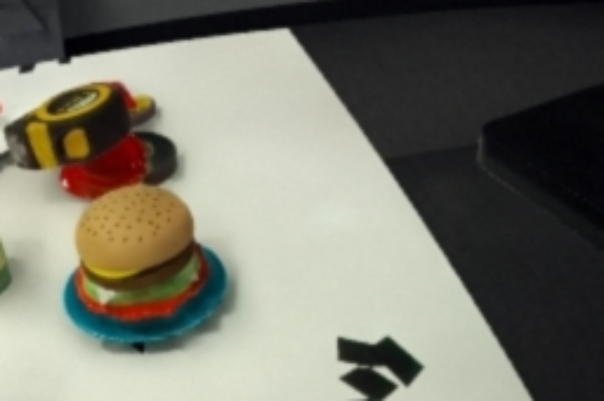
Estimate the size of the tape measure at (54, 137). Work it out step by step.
Actual size ≈ 9.4 cm
Edges: (14, 158), (127, 101)
Size in the image = √((127 - 14)² + (158 - 101)²) = 127 px
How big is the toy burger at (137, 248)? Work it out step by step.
Actual size ≈ 7.5 cm
Edges: (127, 186), (149, 318)
Size in the image = √((149 - 127)² + (318 - 186)²) = 134 px
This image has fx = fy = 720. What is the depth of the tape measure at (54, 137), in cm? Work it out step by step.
Depth = focal length × actual size / size in the image = 720 × 9.4 / 127 = 53.3 cm
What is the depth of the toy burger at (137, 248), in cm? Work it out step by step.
Depth = focal length × actual size / size in the image = 720 × 7.5 / 134 = 40.3 cm
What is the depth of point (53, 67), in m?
0.75
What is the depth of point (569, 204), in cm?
38.9
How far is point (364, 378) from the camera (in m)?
0.37
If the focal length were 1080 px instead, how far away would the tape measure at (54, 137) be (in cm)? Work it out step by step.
Depth = focal length × actual size / size in the image = 1080 × 9.4 / 127 = 79.9 cm
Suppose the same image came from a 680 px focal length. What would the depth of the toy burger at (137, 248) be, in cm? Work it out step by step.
Depth = focal length × actual size / size in the image = 680 × 7.5 / 134 = 38.1 cm
